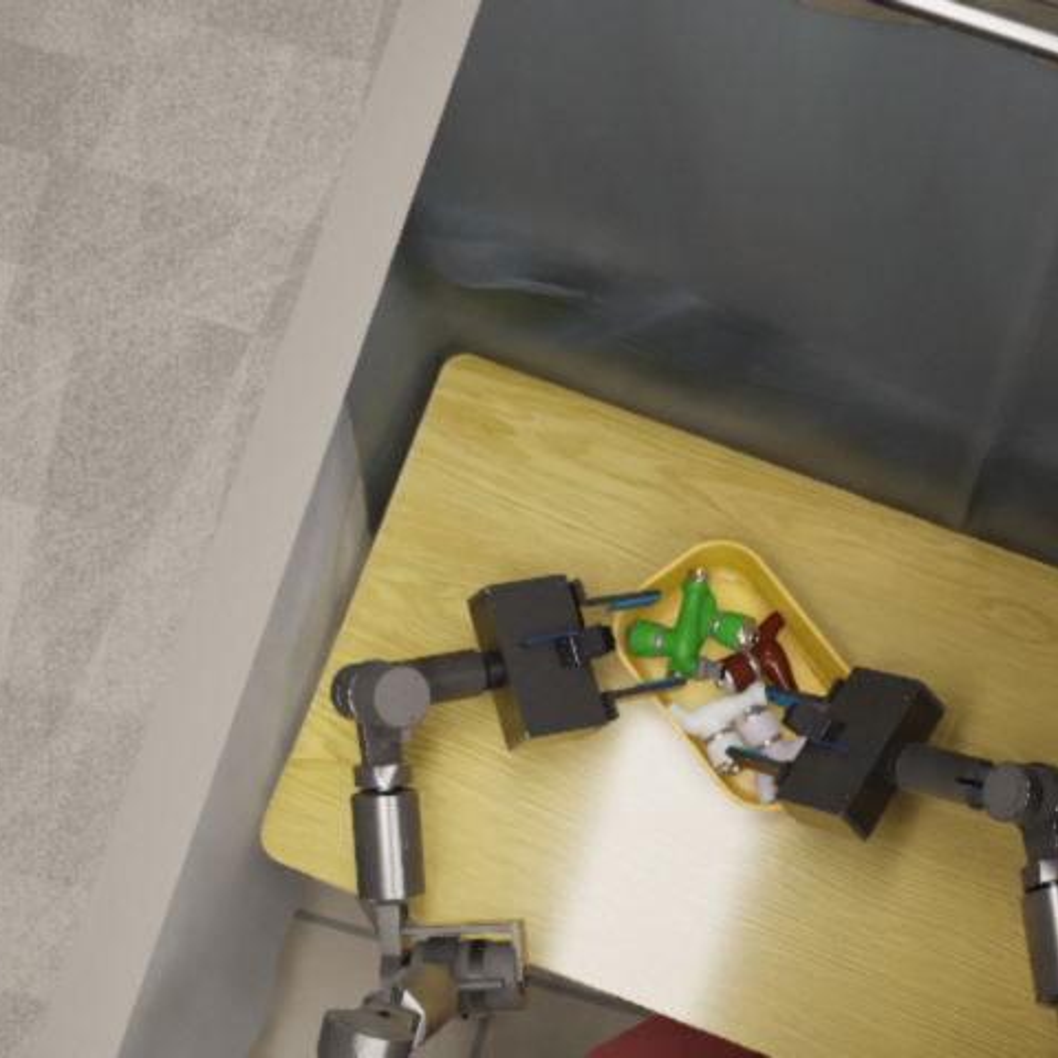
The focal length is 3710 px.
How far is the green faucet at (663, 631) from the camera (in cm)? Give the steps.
Actual size ≈ 7.1 cm
Opposite edges: (623, 638), (700, 625)
Size in pixels = √((700 - 623)² + (638 - 625)²) = 78 px
Distance from the camera = focal length × actual size / size in pixels = 3710 × 7.1 / 78 = 337.7 cm
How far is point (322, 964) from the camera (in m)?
4.150
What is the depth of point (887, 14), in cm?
435.1
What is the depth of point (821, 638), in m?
3.363
